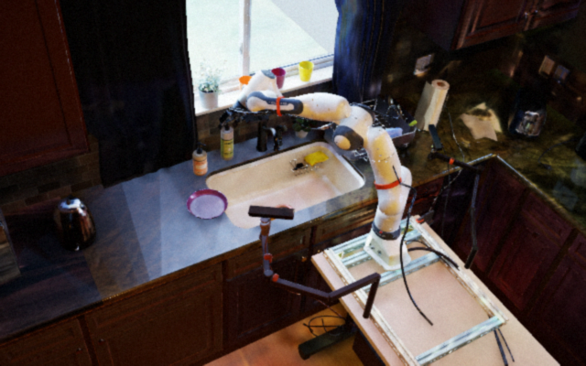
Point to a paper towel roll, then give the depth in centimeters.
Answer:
(439,90), 298.2 centimeters

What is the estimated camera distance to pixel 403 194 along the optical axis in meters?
2.299

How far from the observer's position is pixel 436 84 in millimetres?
3009

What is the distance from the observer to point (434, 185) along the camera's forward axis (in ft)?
9.913

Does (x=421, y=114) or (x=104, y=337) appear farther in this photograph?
(x=421, y=114)

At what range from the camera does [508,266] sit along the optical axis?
10.733 ft

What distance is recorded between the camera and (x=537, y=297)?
317.2cm

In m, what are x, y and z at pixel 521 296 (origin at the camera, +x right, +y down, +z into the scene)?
(1.281, 0.634, 3.249)

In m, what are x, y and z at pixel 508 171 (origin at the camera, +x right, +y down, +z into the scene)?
(1.145, -0.061, 3.076)

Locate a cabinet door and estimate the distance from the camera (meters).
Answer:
(258, 310), 2.905 meters

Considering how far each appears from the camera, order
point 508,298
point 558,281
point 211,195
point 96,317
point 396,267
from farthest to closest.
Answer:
point 508,298, point 558,281, point 211,195, point 396,267, point 96,317

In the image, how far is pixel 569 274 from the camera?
291.1 centimetres

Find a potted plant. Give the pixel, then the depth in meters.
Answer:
(211, 92), 2.661 meters

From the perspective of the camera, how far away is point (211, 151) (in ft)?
9.587

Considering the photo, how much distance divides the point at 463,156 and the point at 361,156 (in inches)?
21.44

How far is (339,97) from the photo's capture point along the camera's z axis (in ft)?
7.304

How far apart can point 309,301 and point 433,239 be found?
32.12 inches

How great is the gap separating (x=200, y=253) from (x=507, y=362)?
1300 mm

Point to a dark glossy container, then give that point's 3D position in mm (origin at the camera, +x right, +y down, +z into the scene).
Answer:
[83,228], at (-846, 183, 2343)

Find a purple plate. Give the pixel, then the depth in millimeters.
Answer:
(211, 209), 2630 millimeters

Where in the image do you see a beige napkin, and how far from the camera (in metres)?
(482,126), 3.235 metres

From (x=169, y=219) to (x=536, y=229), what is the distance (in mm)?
1862

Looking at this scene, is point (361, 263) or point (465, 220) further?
point (465, 220)
